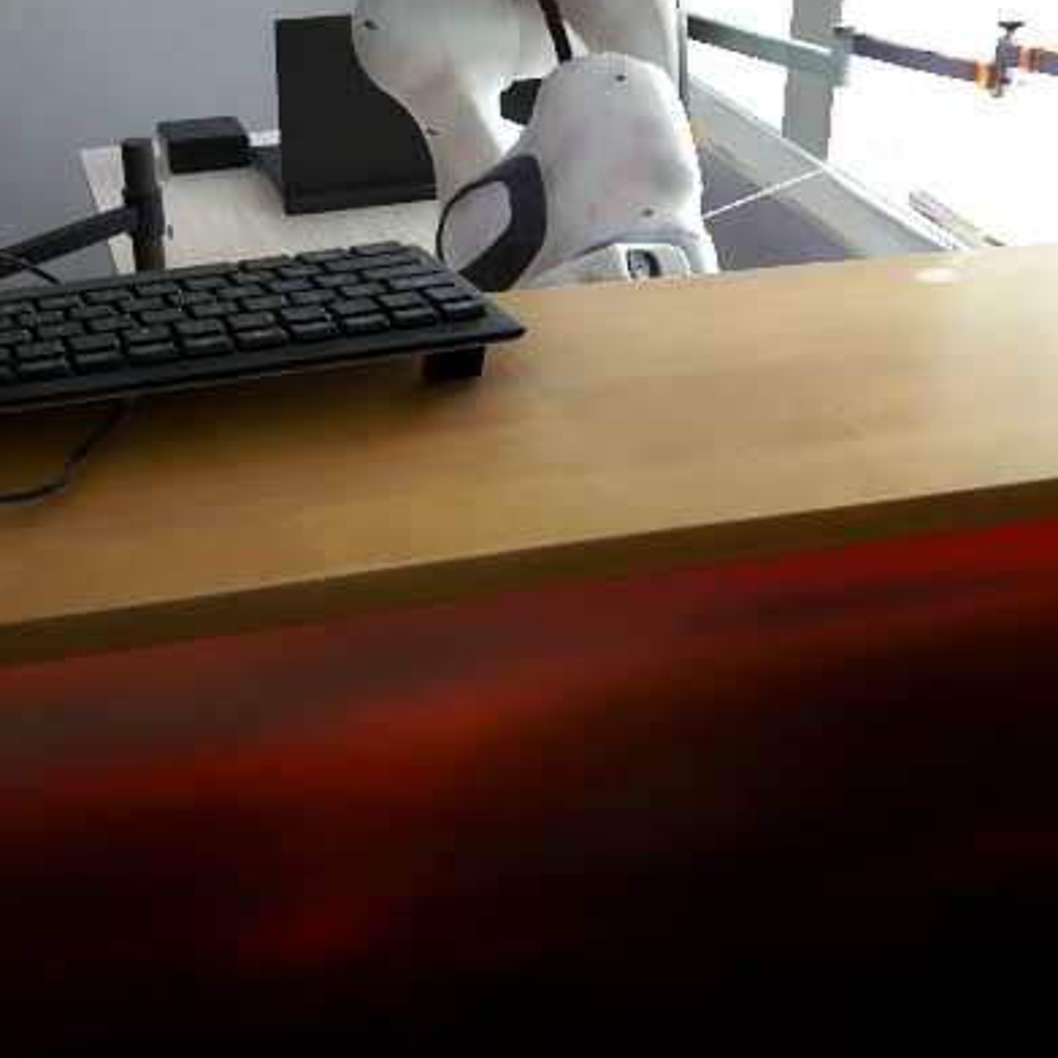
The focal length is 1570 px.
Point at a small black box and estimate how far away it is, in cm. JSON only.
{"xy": [212, 133], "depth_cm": 224.4}
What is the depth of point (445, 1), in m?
1.296
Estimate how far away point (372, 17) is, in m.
1.300
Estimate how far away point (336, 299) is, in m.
0.598
